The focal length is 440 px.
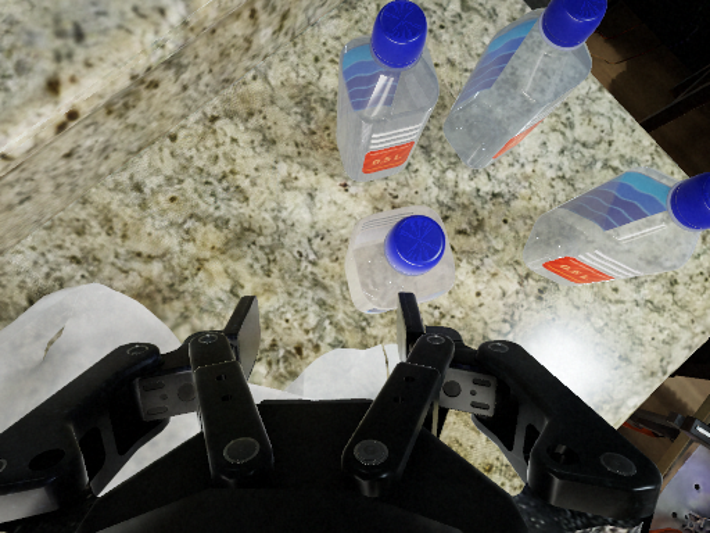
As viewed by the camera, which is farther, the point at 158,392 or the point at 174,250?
the point at 174,250

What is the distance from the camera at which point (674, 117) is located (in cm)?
117.7

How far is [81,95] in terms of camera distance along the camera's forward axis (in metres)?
0.294

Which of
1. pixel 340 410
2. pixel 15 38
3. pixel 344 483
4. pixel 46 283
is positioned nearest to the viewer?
pixel 344 483

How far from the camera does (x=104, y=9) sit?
11.82 inches

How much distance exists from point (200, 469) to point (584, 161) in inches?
17.69

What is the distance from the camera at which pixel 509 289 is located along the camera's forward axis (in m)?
0.409

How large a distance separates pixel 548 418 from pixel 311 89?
1.284ft

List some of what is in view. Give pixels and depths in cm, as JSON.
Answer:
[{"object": "bottle", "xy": [383, 139], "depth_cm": 31.6}]

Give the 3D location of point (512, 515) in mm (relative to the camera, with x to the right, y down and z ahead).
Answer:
(29, 46, 80)

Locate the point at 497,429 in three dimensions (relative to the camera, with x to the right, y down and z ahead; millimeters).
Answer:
(42, 49, 131)

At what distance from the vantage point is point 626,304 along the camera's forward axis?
0.414 meters

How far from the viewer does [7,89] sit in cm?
28.9

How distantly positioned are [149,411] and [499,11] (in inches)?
19.02

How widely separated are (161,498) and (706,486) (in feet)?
1.997

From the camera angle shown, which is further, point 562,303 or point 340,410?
point 562,303

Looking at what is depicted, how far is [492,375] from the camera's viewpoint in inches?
5.06

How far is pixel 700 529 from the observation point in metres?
0.456
